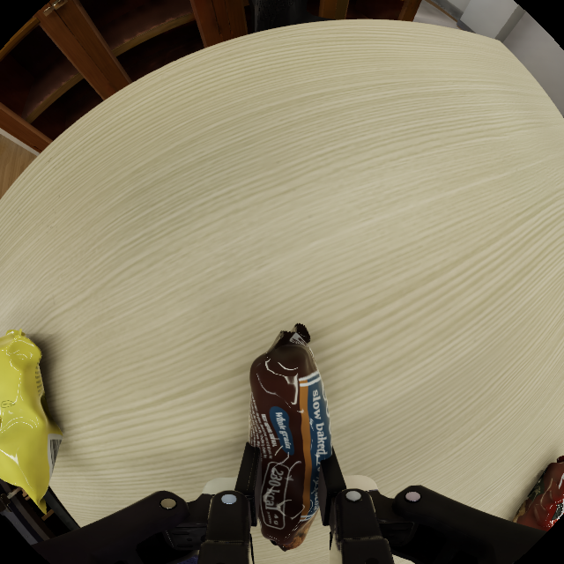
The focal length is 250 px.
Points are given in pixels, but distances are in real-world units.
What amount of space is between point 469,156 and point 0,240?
474 millimetres

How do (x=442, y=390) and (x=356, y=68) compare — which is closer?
(x=442, y=390)

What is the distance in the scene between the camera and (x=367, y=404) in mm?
135

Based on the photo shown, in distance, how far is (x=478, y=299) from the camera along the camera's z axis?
13.9cm

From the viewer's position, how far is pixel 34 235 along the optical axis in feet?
0.49

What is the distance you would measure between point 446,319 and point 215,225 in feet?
0.52

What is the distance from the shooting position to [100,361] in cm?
13.9

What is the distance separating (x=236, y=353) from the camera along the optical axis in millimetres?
138

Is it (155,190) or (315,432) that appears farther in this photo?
(155,190)

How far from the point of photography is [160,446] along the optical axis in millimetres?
133

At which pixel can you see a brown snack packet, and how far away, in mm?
[275,426], 89 mm

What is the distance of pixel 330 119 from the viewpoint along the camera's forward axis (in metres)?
0.15

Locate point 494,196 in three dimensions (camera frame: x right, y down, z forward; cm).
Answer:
(17.4, -7.0, 14.5)

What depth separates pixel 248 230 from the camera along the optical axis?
5.69 inches

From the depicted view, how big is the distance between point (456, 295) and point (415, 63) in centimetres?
23.0

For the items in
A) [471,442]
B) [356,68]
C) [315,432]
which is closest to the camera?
[315,432]

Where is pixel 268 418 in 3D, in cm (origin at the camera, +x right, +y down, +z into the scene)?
(-0.5, 5.2, 8.7)

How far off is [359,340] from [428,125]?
6.95 inches
